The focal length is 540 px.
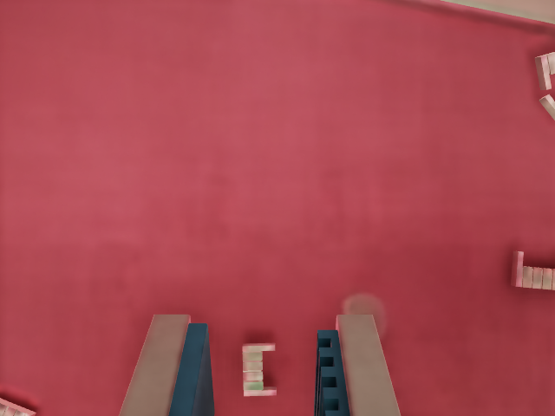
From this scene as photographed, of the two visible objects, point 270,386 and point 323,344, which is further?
point 270,386

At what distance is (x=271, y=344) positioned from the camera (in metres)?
0.124

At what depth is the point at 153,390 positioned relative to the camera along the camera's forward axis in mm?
74

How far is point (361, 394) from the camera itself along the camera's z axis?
0.073m

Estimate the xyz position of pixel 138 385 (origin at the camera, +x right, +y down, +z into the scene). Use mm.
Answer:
(-19, 24, 74)

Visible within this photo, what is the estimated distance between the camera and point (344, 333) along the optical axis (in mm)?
84

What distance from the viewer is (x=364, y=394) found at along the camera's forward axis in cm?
7.3

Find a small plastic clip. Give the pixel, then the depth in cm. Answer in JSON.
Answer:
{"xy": [252, 364], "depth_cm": 12.3}

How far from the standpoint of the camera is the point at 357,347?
0.266 feet

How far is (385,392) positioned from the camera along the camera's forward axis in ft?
0.241

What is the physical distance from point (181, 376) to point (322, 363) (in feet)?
0.069

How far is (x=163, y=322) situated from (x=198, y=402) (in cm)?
1.5

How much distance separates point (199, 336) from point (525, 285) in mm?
79

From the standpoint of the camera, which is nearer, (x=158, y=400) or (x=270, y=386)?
(x=158, y=400)

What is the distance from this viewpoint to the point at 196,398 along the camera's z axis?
75mm

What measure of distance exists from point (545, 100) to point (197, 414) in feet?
0.331

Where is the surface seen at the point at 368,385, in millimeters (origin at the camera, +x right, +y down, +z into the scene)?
(12, 24, 74)
